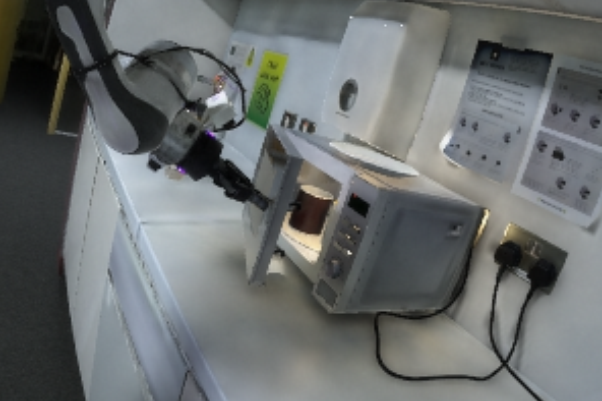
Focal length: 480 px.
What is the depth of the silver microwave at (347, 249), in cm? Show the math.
Actual size ≈ 25.8 cm
Edge pixels: (326, 311), (375, 173)
Size in pixels = √((375 - 326)² + (311 - 173)²) = 146 px
Distance from the camera = focal length × actual size / size in pixels = 480 × 25.8 / 146 = 84.8 cm
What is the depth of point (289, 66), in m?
1.692
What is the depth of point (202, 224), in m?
1.068
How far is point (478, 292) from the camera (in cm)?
88.6
